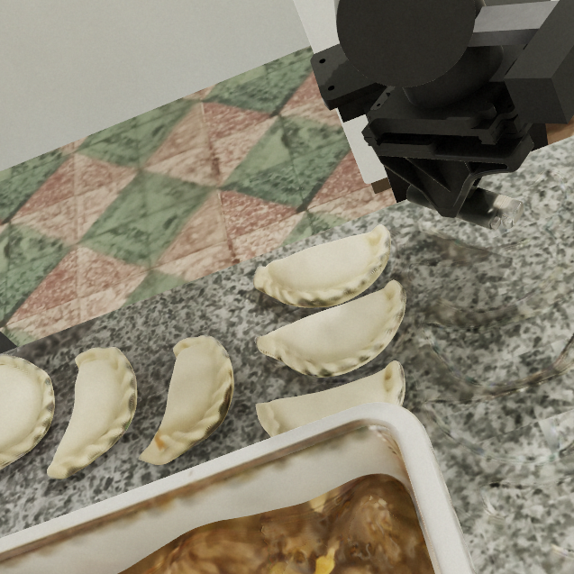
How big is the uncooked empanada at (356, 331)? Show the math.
Physical size ≈ 8.7 cm
Endpoints: (283, 362), (404, 312)
Apparent size = sqrt((404 - 283)^2 + (362 - 312)^2) = 131 px
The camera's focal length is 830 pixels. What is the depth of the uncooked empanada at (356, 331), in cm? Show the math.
Depth = focal length * physical size / apparent size = 830 * 8.7 / 131 = 55.1 cm
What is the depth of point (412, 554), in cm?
41.1
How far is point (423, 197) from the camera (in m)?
0.556
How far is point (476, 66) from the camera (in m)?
0.426
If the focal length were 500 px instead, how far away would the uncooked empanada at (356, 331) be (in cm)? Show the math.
Depth = focal length * physical size / apparent size = 500 * 8.7 / 131 = 33.2 cm
